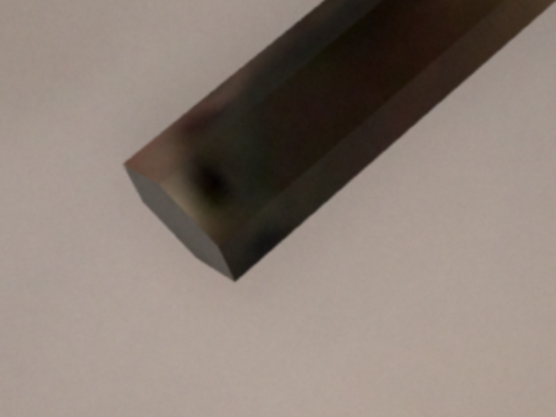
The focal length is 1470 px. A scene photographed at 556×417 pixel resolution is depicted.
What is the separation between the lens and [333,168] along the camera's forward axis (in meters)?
0.14

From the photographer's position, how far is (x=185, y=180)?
13.4 cm

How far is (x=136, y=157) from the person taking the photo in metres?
0.14

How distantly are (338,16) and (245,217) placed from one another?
22 millimetres

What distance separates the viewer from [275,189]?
5.31 inches

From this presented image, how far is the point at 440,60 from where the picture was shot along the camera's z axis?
5.50 inches

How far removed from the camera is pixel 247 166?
0.14 m

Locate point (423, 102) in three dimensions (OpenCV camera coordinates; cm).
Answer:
(1.4, -1.0, 14.3)

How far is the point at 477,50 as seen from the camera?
0.471 feet

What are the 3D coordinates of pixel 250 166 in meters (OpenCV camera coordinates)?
(-0.002, -0.004, 0.135)

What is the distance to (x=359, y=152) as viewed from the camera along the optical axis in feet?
0.46

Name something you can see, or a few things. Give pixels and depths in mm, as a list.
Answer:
- dark hexagonal rod (336, 117): 137 mm
